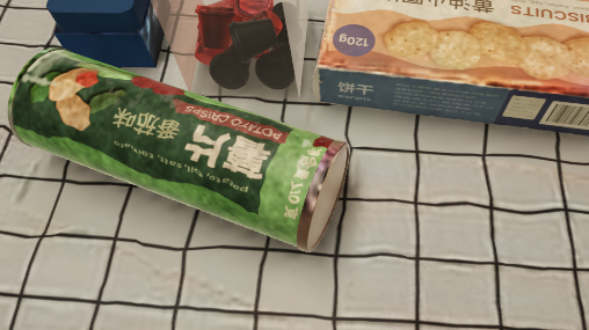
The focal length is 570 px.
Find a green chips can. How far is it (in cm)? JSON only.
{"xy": [281, 165], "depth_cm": 30.5}
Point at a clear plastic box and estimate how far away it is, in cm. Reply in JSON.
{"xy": [218, 13], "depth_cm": 33.6}
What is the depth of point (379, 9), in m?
0.386
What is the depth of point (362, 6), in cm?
38.8
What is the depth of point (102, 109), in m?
0.327
